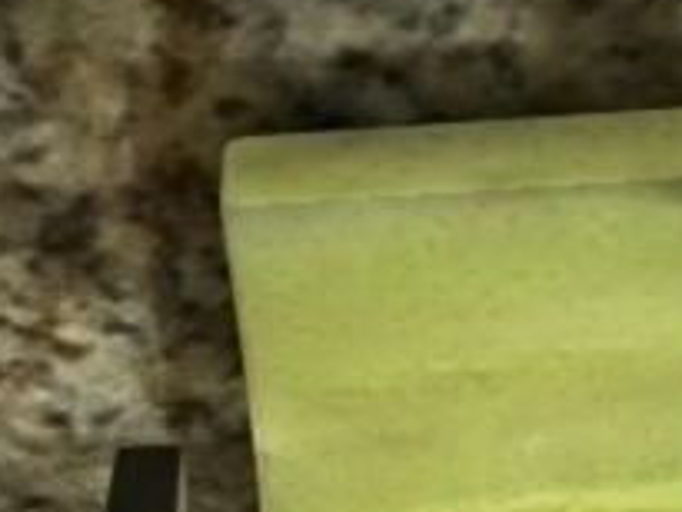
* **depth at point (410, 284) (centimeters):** 17.6
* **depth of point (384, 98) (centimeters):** 17.6
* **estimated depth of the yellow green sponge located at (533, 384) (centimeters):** 18.8
